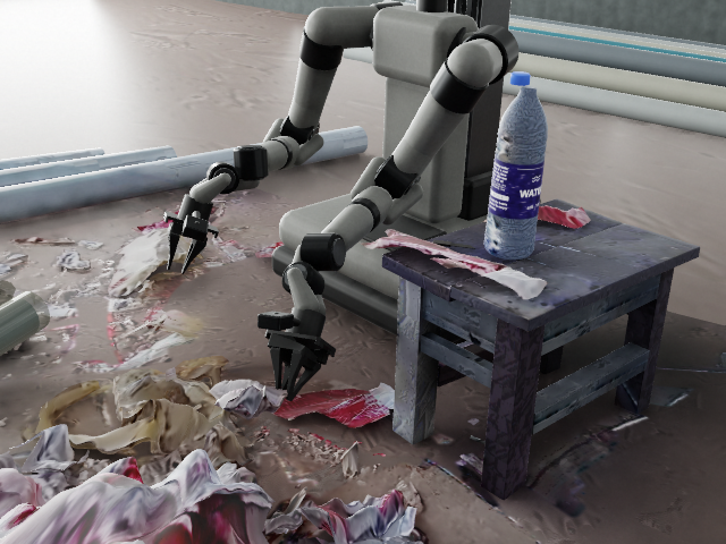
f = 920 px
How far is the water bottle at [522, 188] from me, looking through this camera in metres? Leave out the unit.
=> 1.37
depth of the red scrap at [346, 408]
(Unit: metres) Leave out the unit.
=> 1.58
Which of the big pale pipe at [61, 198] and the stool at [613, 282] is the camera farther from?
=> big pale pipe
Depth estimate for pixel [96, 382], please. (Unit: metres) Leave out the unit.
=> 1.63
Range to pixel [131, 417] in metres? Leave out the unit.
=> 1.51
